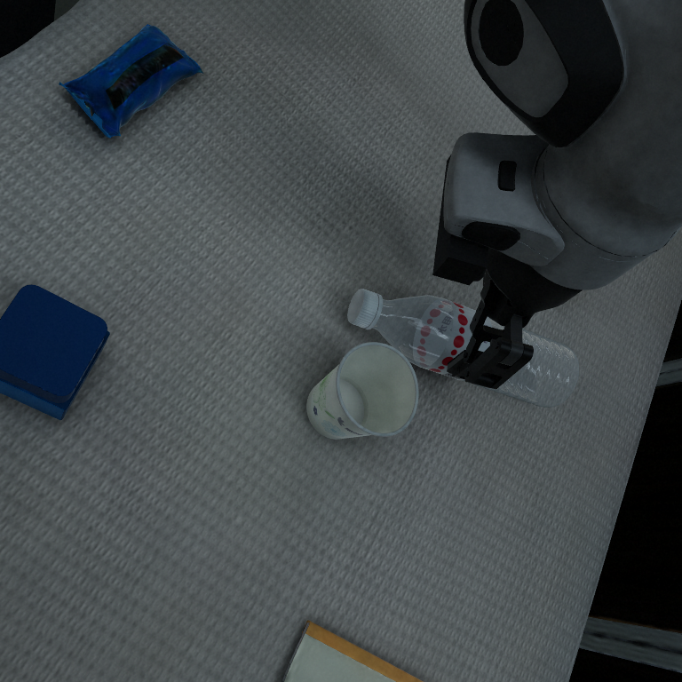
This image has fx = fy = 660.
**Question:** Estimate the distance between the camera and the white paper cup at (383, 376). Use cm.
**Answer:** Its depth is about 54.0cm.

**Question:** How far away from the viewer does the blue block at (55, 365) sit? Use cm.
**Answer:** I'd say 42.0cm.

**Question:** Which one is more in the foreground, the spot at pixel (471, 558) or the spot at pixel (161, 517)?
**Answer:** Going with the spot at pixel (161, 517).

**Question:** Depth reading at the blue packet at (107, 97)? Use cm.
**Answer:** Looks like 52.5cm.

**Question:** please estimate depth for the spot at pixel (264, 233)
Use cm.
**Answer:** The camera is 58.6cm from the spot at pixel (264, 233).

**Question:** The spot at pixel (463, 91) and the spot at pixel (87, 55): which of them is farther from the lens?
**Answer:** Probably the spot at pixel (463, 91).

**Question:** What distance is the spot at pixel (637, 468) from the camera at? Use cm.
**Answer:** Looks like 105.7cm.

